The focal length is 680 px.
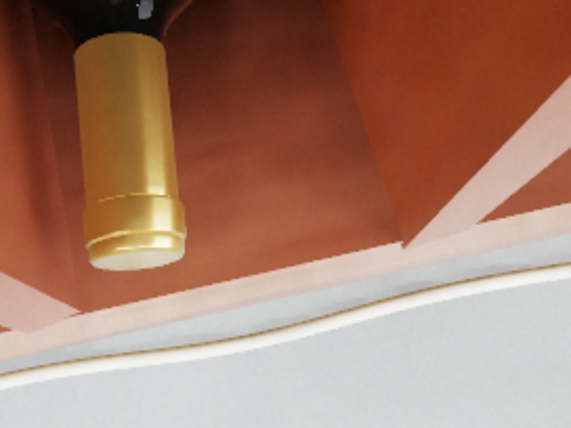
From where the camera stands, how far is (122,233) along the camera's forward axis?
165mm

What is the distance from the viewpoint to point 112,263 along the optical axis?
6.95 inches

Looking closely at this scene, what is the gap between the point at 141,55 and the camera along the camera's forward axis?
0.179 meters

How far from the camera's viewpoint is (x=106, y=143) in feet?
0.561

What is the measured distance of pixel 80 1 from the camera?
179 mm

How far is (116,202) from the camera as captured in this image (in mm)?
166
